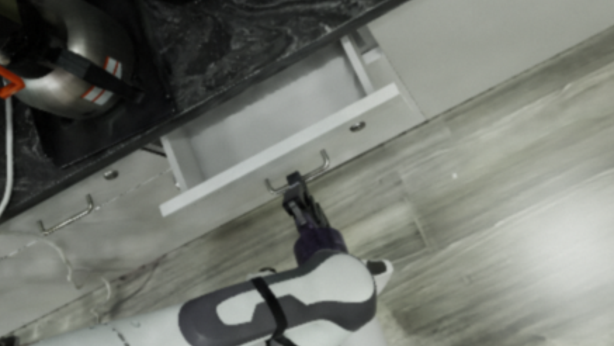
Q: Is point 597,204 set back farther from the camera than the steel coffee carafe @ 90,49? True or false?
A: True
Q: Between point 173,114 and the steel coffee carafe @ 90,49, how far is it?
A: 144 millimeters
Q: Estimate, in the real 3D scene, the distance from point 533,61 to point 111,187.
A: 966 millimeters
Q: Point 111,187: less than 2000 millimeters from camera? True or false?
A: True
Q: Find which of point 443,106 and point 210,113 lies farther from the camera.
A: Point 443,106
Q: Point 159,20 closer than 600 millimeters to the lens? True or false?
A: False
